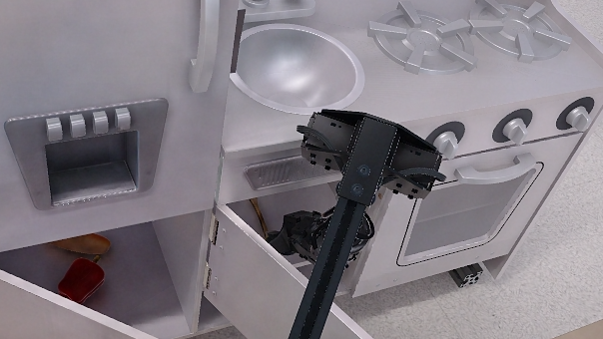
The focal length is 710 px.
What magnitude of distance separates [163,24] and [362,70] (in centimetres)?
32.8

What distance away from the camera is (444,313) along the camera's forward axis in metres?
1.209

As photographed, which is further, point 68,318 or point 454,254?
point 454,254

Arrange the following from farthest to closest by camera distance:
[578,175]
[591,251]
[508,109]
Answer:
[578,175] → [591,251] → [508,109]

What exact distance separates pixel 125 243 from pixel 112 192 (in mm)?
383

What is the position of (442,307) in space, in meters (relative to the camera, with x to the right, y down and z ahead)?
(0.242, 0.237, 1.217)

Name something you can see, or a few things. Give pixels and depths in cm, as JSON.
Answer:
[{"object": "oven knob", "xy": [444, 140], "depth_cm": 83.5}]

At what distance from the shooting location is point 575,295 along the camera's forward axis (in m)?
1.286

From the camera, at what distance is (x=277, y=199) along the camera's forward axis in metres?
1.018

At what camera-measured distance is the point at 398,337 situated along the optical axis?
1161 millimetres

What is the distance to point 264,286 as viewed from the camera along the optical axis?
2.564 ft

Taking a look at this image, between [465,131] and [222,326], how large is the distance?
1.402ft

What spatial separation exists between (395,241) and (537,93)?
278 mm

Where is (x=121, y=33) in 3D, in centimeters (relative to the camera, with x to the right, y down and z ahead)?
(-14.2, -10.7, 55.8)

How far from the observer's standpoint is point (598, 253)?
1.368 m

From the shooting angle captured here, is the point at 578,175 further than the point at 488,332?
Yes

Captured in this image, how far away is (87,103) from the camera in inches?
23.39

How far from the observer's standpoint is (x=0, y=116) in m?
0.568
